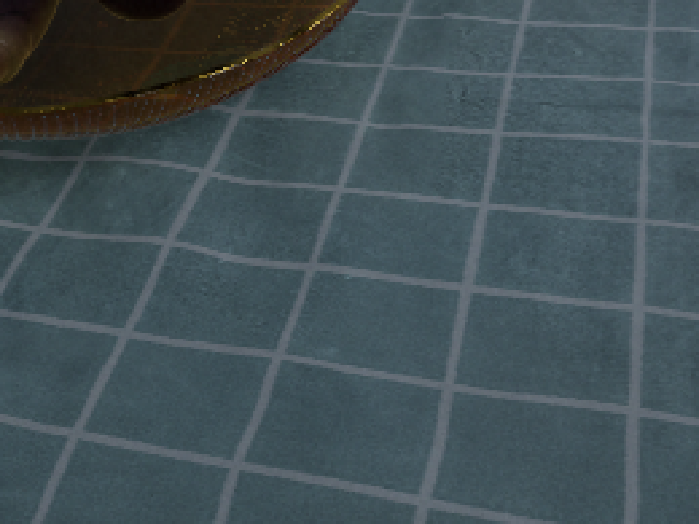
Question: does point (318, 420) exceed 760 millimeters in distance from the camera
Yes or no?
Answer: no

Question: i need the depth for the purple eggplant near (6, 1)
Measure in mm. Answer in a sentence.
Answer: Along the camera's viewing axis, the purple eggplant near (6, 1) is 436 millimeters out.

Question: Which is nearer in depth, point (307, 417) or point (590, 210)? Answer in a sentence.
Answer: Between point (590, 210) and point (307, 417), the nearer to the camera turns out to be point (307, 417).

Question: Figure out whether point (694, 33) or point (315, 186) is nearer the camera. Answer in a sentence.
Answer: Of point (694, 33) and point (315, 186), the one nearer the lens is point (315, 186).

